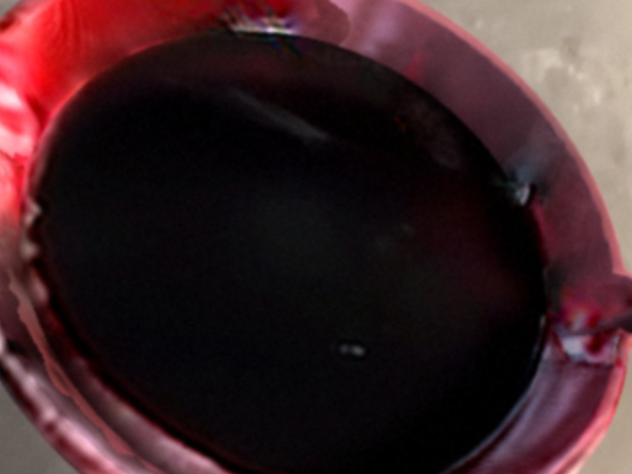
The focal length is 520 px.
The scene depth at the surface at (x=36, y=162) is 15.0 cm.
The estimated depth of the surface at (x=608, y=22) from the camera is 33.6 cm.
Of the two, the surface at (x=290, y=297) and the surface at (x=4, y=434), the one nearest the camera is the surface at (x=290, y=297).
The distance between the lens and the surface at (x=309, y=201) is 16.2 cm.
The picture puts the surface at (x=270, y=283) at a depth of 14.6 cm.
